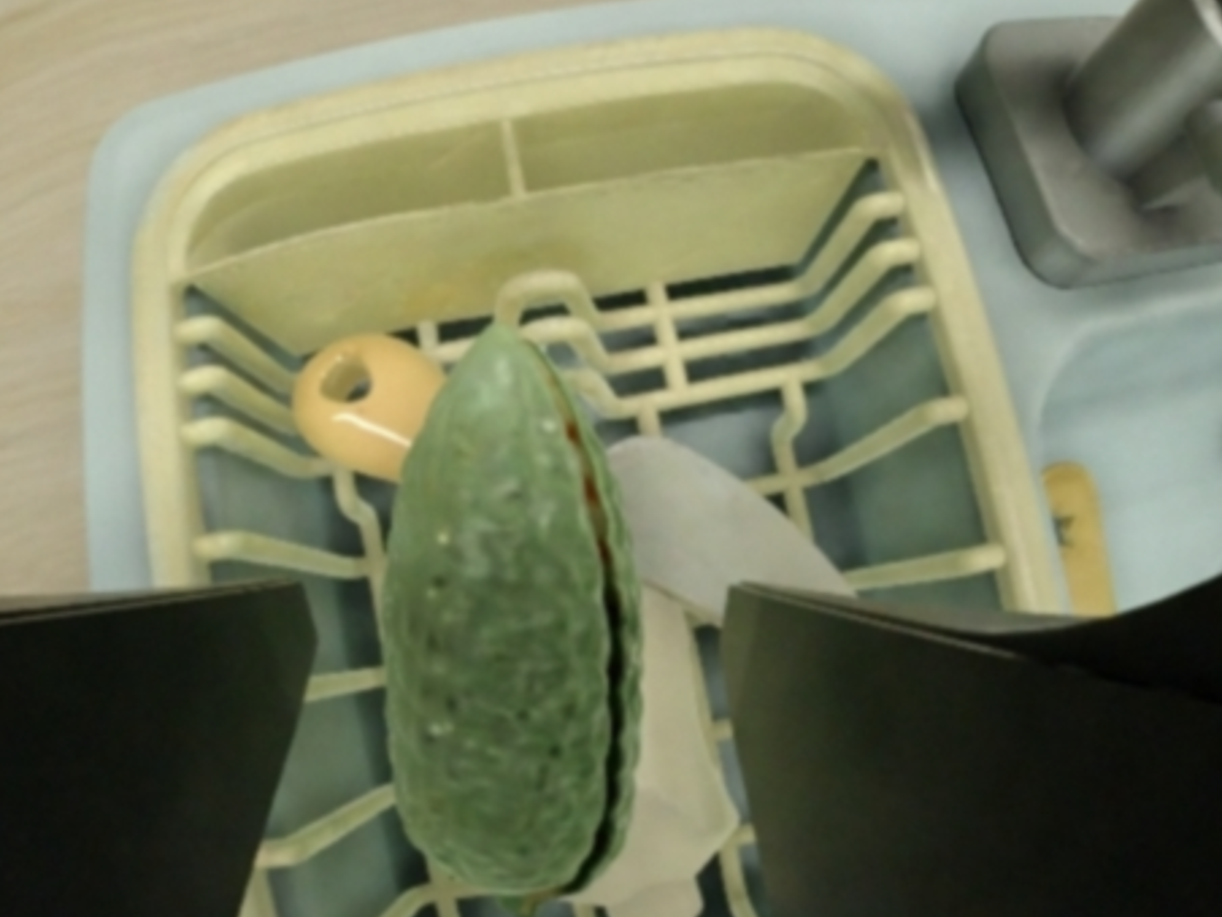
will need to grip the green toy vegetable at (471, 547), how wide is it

4 cm.

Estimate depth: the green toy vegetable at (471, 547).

12 cm.

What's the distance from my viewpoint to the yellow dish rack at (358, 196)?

16 cm.

